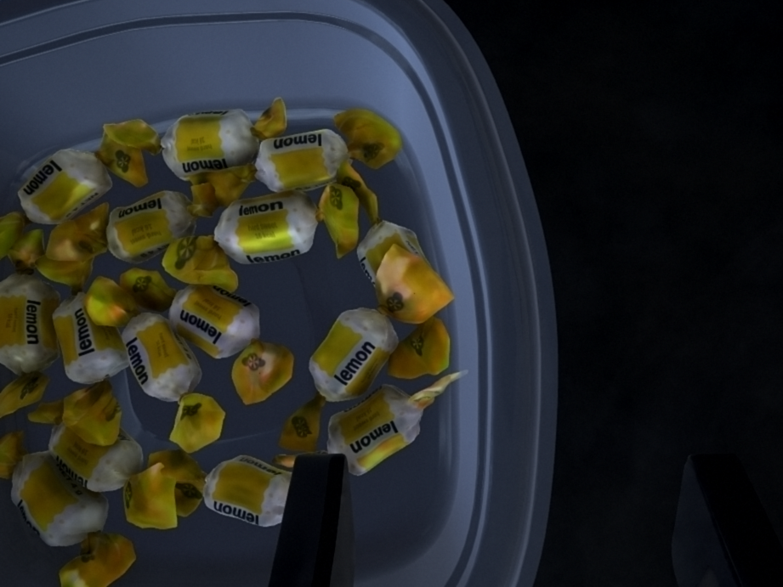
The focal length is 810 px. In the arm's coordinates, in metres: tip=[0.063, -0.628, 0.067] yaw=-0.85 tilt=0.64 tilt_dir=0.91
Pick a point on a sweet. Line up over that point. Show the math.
Sweet: pixel (180, 374)
Spot straight below the gripper: (520, 466)
Error right in the image ≈ -0.089 m
Error up in the image ≈ 0.018 m
Image right, in the arm's axes = (cos(yaw), sin(yaw)) = (cos(-0.85), sin(-0.85)) = (0.660, -0.751)
Image up, in the arm's axes = (-sin(yaw), cos(yaw)) = (0.751, 0.660)
Move = error right × image right + error up × image up = -0.089 × (0.660, -0.751) + 0.018 × (0.751, 0.660) = (-0.045, 0.079) m
New position = tip + move = (0.063, -0.628) + (-0.045, 0.079) = (0.018, -0.549) m
Length of the move = √((-0.045)² + 0.079²) = 0.091 m
Lined up already (within 0.02 m)? 0.091 ≥ 0.02, so no
